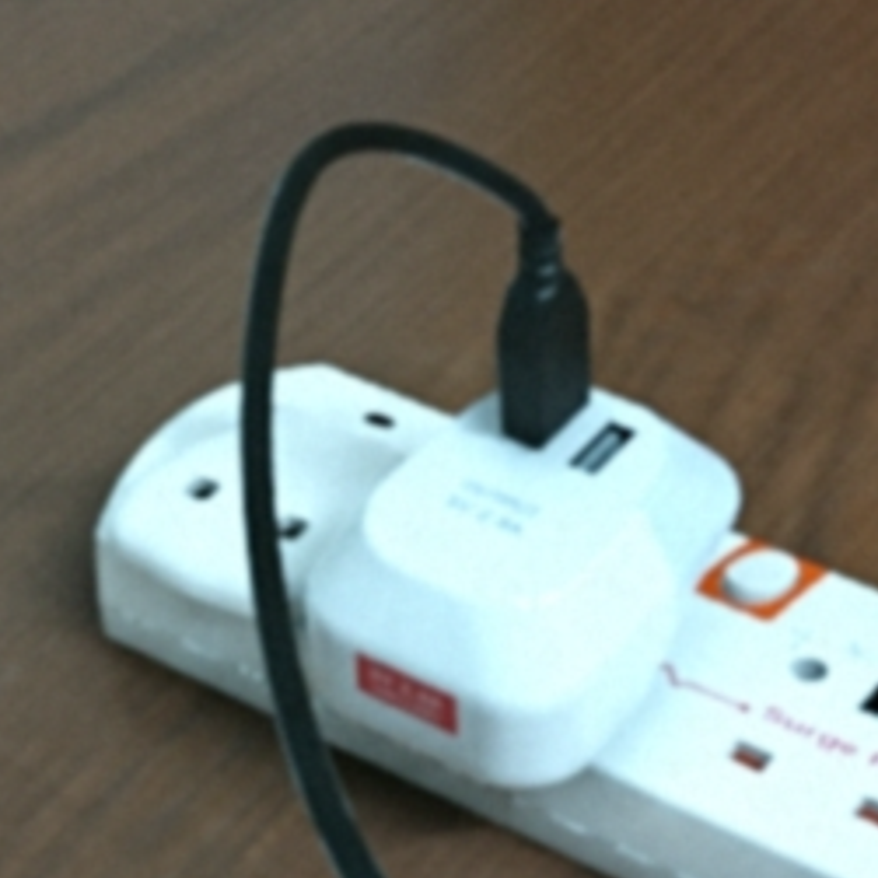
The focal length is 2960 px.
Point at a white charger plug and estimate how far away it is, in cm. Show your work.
Position in the image: (452, 568)
Opposite edges: (417, 751), (601, 392)
Size in the image = √((601 − 417)² + (751 − 392)²) = 403 px
Actual size ≈ 6.6 cm
Distance = focal length × actual size ÷ size in the image = 2960 × 6.6 ÷ 403 = 48.5 cm
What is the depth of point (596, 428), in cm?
47.0
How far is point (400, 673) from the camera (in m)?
0.452
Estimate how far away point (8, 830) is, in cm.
49.2
